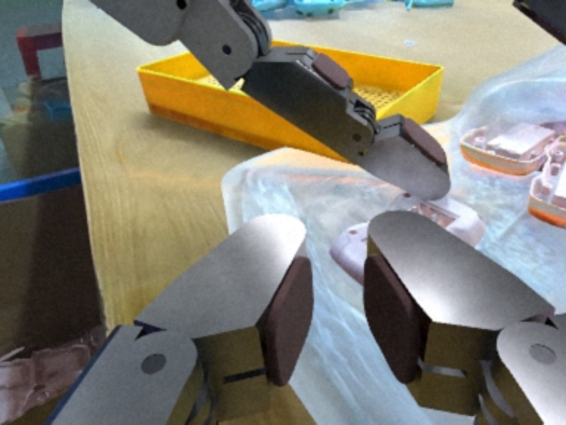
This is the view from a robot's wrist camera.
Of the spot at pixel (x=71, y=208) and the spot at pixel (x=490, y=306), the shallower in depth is the spot at pixel (x=490, y=306).
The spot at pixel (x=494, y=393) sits 8.7 cm from the camera.
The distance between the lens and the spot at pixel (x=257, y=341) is 10.0 cm.
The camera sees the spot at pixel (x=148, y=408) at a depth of 8.1 cm.
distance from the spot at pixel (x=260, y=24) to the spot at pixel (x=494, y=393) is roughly 20.8 cm
